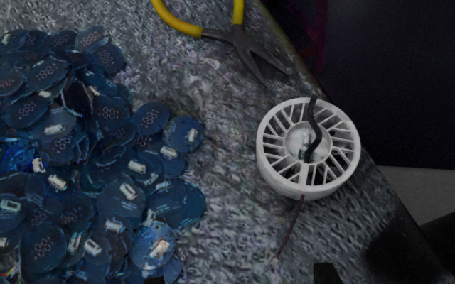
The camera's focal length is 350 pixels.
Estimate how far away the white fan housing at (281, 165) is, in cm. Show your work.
True size ~ 6.1 cm
Endpoints: (256, 145), (320, 198)
Size in pixels = sqrt((320 - 256)**2 + (198 - 145)**2) = 83 px
Depth = focal length * true size / size in pixels = 350 * 6.1 / 83 = 25.7 cm
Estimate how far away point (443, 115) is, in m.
1.10
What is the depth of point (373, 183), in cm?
26.8
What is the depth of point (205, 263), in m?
0.25
